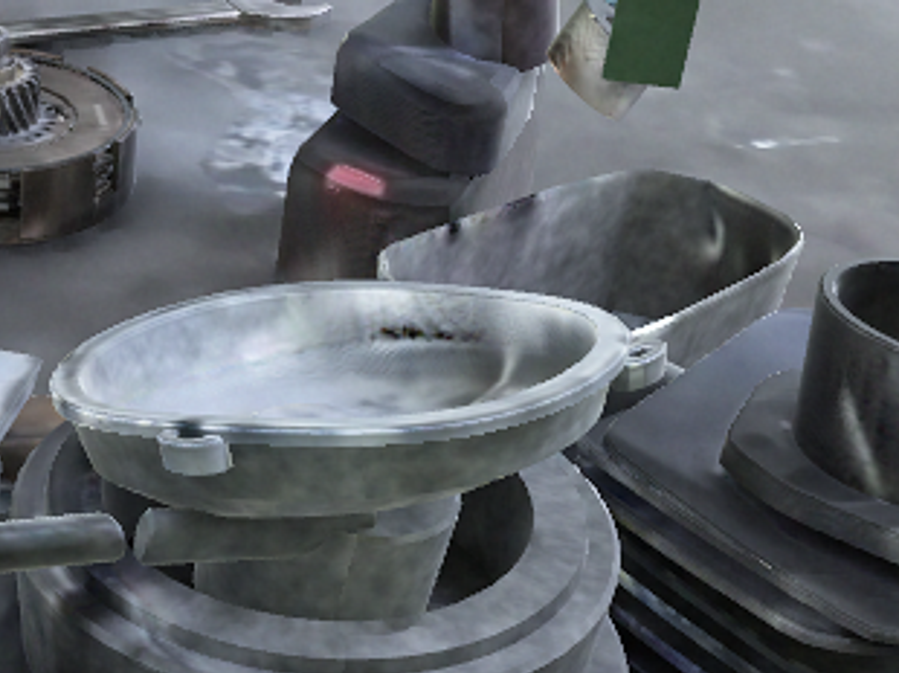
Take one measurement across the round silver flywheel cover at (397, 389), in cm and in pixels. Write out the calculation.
True size ≈ 14.0 cm
Edge pixels: (92, 466), (628, 332)
Size in the image = √((628 - 92)² + (466 - 332)²) = 552 px
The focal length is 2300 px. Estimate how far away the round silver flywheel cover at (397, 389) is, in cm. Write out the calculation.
Distance from the camera = focal length · true size / size in the image = 2300 · 14.0 / 552 = 58.3 cm
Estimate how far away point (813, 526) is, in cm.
62.9
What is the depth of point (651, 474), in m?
0.657
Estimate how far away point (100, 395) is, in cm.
61.8
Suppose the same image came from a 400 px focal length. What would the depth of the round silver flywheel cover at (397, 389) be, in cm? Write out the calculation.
Distance from the camera = focal length · true size / size in the image = 400 · 14.0 / 552 = 10.1 cm
